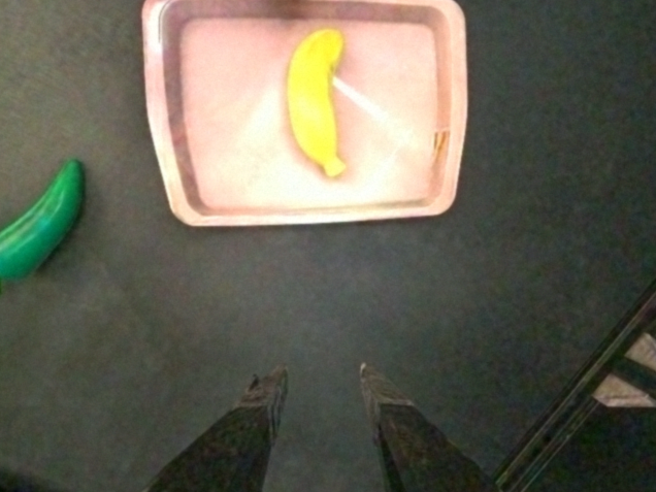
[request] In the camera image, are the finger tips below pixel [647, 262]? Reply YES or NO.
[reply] YES.
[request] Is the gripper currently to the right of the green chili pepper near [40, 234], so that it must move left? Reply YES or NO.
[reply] YES
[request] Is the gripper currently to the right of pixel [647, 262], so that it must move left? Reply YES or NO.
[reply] NO
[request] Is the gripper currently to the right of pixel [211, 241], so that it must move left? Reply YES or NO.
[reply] YES
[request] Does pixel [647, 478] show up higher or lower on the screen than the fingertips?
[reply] Pixel [647, 478] is lower in the image.
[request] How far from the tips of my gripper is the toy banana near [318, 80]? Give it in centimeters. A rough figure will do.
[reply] 16 cm in a straight line.
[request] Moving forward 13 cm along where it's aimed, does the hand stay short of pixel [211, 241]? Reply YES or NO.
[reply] NO
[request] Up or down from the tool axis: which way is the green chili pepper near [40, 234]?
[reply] It's up in the gripper's frame.
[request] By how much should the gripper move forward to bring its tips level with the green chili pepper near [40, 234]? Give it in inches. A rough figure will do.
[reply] Approx. 3 in.
